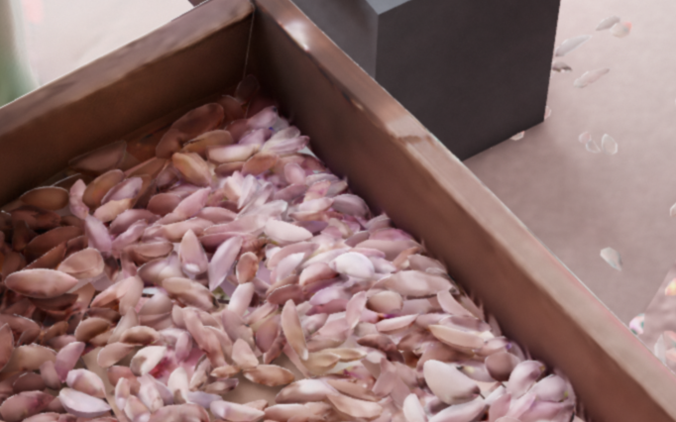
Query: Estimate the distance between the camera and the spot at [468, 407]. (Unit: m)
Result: 1.093 meters
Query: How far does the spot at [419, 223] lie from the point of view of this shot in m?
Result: 1.152 meters
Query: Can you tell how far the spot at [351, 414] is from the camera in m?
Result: 1.096 meters
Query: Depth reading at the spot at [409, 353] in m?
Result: 1.132 meters
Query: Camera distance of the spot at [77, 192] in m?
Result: 1.172 meters
